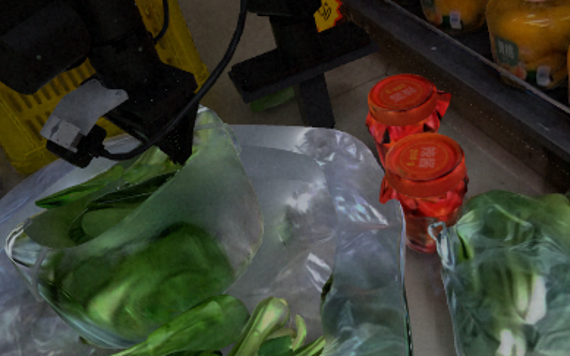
How do the surface at [554, 220] and the bok choy near [154, 163] compare, which is closer to the camera?
surface at [554, 220]

Measure the straight-line distance from the surface at [172, 277] to the bok choy near [154, 163]. (Unit: cm) Round it. Leave out the unit.
12

How far is the surface at [553, 106] from where the picture was taken, in cm? Round it. Leave out the unit.
62

How far apart, point to point, are the surface at [227, 167] and the surface at [553, 106], in cm? Round it. Leave out the unit.
40

Tell me the depth offset from the surface at [290, 350] to the surface at [172, 277]. (Unit: cm) Round it. Leave out the unit.
11

